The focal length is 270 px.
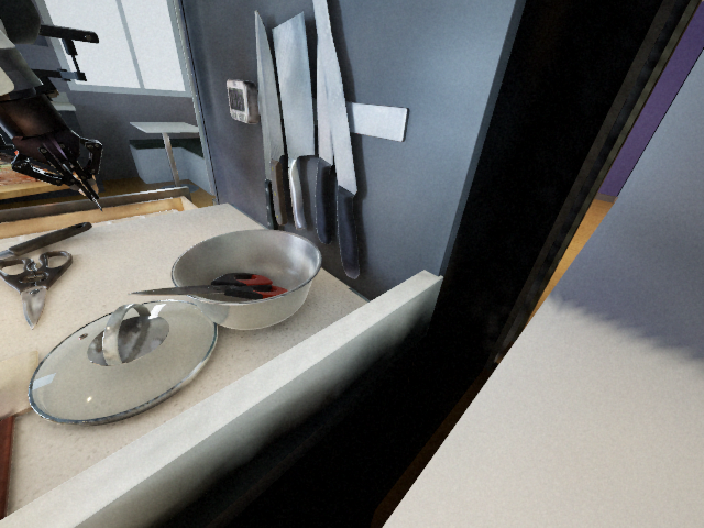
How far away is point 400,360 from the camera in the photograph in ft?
1.21

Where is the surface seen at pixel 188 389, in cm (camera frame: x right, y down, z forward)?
(-17.7, 13.6, 29.5)

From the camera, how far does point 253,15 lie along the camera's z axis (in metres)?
0.44

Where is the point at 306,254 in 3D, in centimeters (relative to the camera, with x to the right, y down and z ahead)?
(-7.5, -1.5, 44.5)

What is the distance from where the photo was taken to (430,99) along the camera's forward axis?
0.893 feet

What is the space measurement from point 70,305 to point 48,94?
1.279 ft

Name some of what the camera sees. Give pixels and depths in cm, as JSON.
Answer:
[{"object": "cleaver", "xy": [296, 134], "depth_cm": 42.6}, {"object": "black scissors", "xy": [30, 297], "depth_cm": 38.9}, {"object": "glass pot lid", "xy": [149, 361], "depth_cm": 29.0}, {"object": "knife", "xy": [323, 163], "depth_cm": 40.0}]

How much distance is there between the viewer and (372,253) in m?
0.41

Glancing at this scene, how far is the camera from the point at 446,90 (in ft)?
0.85

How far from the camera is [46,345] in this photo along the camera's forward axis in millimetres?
329

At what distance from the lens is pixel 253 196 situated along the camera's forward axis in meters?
0.66

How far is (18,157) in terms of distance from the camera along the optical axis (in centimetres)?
44.3

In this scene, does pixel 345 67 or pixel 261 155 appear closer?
pixel 345 67

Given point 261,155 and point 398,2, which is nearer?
point 398,2

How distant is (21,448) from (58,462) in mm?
41

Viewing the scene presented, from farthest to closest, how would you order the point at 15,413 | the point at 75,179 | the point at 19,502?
the point at 75,179
the point at 15,413
the point at 19,502

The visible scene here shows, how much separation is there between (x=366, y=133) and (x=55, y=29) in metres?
1.28

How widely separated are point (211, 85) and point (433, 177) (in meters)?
0.63
